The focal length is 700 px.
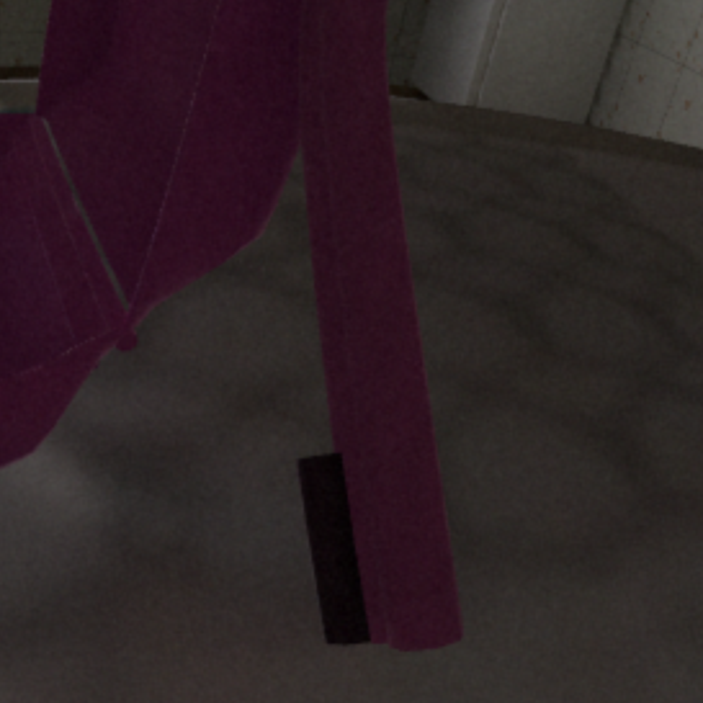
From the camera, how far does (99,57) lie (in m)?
0.100

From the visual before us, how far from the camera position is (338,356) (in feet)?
0.126

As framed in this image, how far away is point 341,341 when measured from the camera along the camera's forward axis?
0.126ft

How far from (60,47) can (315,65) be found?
0.077 m

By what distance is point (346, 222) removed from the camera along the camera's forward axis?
38 mm

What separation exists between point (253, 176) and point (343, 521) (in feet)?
0.092

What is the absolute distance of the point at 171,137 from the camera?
0.075 m

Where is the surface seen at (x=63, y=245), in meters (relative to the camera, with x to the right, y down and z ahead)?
(-0.033, -0.012, 0.074)

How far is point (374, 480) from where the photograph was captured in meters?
0.036

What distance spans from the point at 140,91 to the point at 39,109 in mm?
26

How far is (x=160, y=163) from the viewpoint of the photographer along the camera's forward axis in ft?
0.242

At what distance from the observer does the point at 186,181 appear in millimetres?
49

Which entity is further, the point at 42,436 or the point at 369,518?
the point at 42,436

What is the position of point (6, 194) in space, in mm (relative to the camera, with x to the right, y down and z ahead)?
(-50, -22, 90)

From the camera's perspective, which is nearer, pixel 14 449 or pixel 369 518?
pixel 369 518

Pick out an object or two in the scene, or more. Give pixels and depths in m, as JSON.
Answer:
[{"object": "pink case", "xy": [204, 124], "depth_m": 0.046}]
